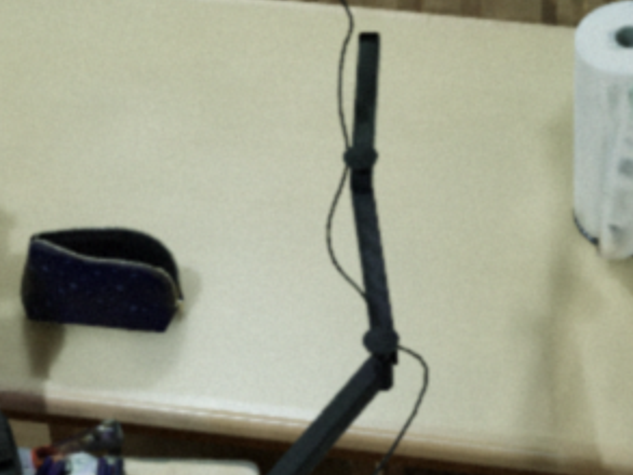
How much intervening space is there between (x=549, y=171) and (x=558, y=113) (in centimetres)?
11.0

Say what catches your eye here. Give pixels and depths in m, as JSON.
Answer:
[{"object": "dark blue purse", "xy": [98, 270], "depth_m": 3.850}]

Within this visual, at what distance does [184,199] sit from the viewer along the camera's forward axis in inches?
160.86

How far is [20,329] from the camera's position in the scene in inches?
155.05

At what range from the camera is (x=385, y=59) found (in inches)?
167.60

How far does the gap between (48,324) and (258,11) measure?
2.035ft

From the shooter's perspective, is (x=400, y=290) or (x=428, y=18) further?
(x=428, y=18)

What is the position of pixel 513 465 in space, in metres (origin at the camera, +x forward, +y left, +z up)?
(3.769, -0.228, -0.265)

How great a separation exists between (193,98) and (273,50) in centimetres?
13.5

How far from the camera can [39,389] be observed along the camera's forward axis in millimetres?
3865

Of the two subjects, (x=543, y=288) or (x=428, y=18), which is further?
(x=428, y=18)

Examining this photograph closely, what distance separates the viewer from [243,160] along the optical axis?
13.555ft

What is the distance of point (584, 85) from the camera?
12.581 feet

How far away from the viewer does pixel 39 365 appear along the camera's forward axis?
153.25 inches

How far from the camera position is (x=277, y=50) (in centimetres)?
428.0

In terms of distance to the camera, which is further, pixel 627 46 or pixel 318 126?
pixel 318 126

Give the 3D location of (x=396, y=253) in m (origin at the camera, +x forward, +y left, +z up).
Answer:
(3.997, -0.098, -0.020)

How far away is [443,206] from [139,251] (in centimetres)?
40.3
